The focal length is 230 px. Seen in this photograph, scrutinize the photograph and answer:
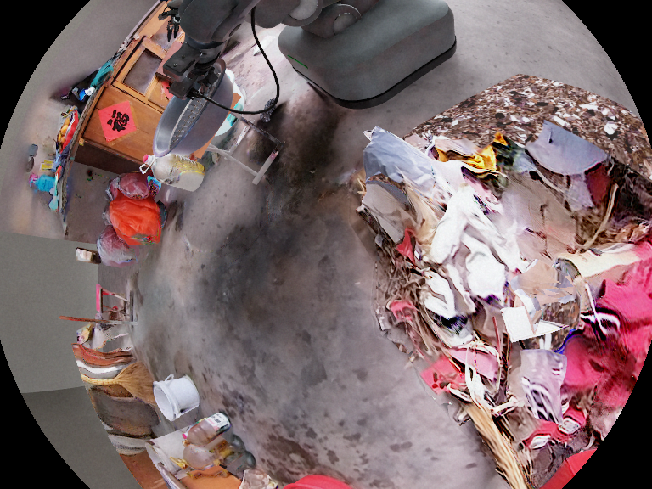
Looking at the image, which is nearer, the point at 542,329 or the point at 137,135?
the point at 542,329

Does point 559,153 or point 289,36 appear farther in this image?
point 289,36

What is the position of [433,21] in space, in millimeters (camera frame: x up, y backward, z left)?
(691, -433, -333)

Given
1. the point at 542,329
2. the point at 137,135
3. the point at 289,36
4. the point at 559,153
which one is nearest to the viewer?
the point at 542,329

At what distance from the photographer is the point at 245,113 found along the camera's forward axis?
352 mm

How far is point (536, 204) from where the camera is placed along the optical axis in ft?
1.473

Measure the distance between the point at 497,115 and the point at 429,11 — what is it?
1.323 ft

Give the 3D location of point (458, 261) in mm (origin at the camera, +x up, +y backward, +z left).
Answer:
(-40, -502, -318)

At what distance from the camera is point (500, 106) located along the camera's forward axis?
514 millimetres

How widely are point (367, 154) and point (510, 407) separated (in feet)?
2.591

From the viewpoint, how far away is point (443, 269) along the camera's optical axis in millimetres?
526

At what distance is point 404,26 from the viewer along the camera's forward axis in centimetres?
45.5

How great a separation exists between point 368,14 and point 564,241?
91.3cm

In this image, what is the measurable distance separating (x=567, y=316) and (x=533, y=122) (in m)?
0.552

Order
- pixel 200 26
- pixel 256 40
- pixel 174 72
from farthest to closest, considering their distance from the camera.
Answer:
pixel 256 40
pixel 174 72
pixel 200 26

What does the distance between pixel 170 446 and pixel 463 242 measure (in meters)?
1.756

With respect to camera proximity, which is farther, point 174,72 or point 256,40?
point 256,40

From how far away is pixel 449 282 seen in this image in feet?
1.718

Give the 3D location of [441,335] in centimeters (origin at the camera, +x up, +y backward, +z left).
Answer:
(-24.6, -54.4, -31.2)

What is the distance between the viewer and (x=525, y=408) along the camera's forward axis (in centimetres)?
34.3

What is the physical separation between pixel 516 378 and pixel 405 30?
101.6cm

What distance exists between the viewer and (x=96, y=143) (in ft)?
2.070

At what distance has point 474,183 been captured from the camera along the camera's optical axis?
0.509 meters
